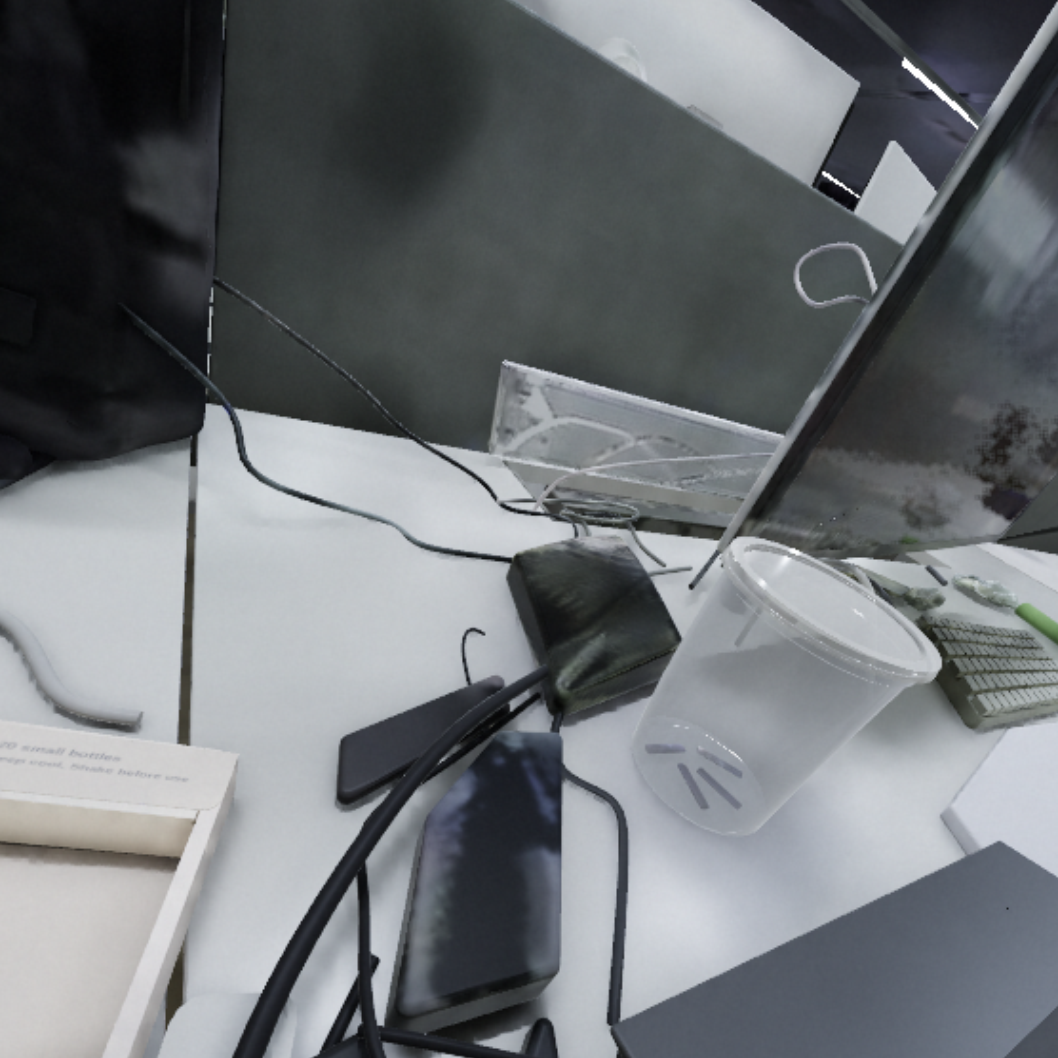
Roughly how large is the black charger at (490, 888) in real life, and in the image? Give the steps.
Actual size ≈ 12.6 cm
Endpoints: (467, 1019), (520, 730)
Size in pixels = √((520 - 467)² + (1019 - 730)²) = 294 px
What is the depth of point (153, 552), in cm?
35.6
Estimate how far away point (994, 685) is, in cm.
57.6
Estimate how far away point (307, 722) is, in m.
0.290
